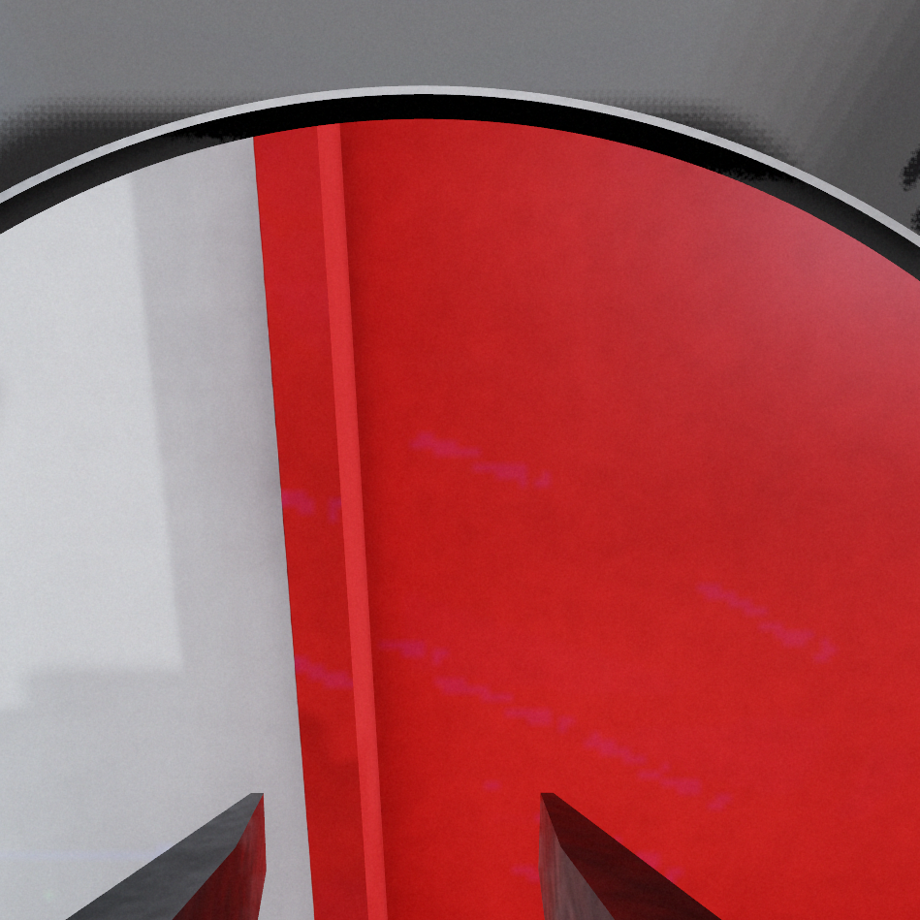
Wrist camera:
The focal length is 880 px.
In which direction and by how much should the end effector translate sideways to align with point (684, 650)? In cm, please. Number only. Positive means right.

4.9

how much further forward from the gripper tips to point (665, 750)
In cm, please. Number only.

5.5

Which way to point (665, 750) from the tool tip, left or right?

right

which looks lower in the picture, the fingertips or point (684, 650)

the fingertips

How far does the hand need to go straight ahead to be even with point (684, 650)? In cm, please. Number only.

5.5

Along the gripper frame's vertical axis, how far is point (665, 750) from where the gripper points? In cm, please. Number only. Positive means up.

-1.7

